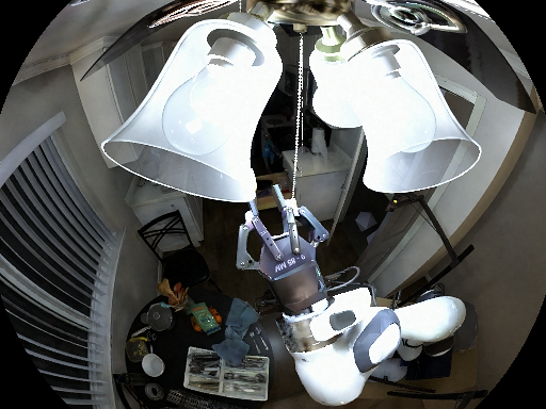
Which one's further back, the spot at (431, 315) or the metallic ceiling fixture at pixel (403, 23)?
(A) the spot at (431, 315)
(B) the metallic ceiling fixture at pixel (403, 23)
=> A
Which one's further back, the spot at (223, 363) or the spot at (307, 18)?
(A) the spot at (223, 363)
(B) the spot at (307, 18)
=> A
Which one's further back, the clear glass saucepan lid at pixel (156, 313) or the spot at (357, 393)?
(A) the clear glass saucepan lid at pixel (156, 313)
(B) the spot at (357, 393)
=> A
